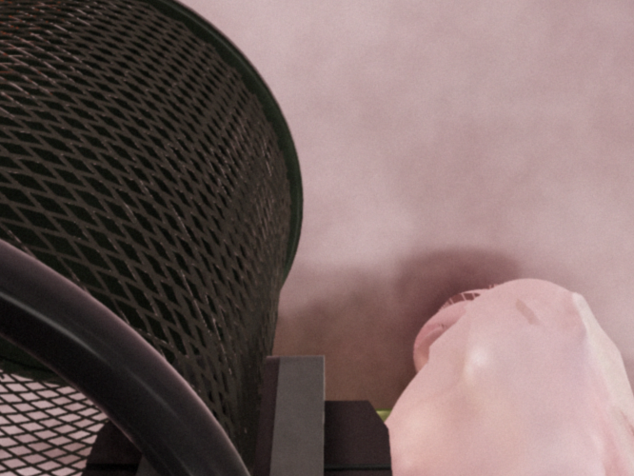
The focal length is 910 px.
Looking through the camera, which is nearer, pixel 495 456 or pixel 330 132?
pixel 495 456

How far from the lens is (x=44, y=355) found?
0.070 metres

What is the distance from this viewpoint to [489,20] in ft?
0.700

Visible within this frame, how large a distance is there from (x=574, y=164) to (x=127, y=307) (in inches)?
4.70

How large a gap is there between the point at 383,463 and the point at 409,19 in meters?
0.142

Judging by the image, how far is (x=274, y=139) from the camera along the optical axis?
158 millimetres

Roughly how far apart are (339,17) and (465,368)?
0.294 feet

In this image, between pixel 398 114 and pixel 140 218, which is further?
pixel 398 114

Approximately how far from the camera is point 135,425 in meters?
0.073

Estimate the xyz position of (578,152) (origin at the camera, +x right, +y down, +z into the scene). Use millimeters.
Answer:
(67, -22, 229)

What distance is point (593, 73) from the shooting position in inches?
8.60

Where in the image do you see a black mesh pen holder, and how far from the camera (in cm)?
(94,185), 16.6 cm

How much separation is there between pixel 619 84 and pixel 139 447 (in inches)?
7.01

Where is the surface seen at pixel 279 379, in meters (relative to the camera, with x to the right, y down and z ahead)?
(-0.004, 0.015, 0.101)

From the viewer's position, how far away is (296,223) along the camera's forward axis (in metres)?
0.168

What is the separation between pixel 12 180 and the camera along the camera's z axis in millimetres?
88

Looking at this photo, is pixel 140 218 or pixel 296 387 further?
pixel 140 218

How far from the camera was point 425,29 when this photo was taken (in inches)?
8.48
